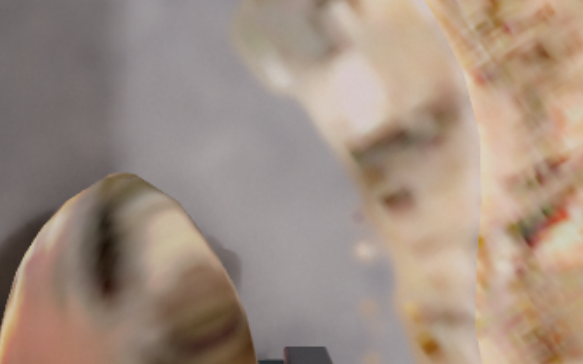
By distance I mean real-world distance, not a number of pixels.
> How far is the point at (x=254, y=262) to the point at (x=425, y=310)? Reply in plain English.
The Euclidean distance from the point at (x=254, y=262) to the point at (x=425, y=310) measures 2.2 cm.
> Between the point at (x=32, y=354) and the point at (x=348, y=199), which is at greater depth? Reply in plain English.
Between the point at (x=348, y=199) and the point at (x=32, y=354), the one that lies farther from the camera is the point at (x=348, y=199).
> Estimate the camera's range to the point at (x=425, y=310). Reply in plain English.
The distance from the camera to the point at (x=425, y=310) comes out to 16.3 cm.
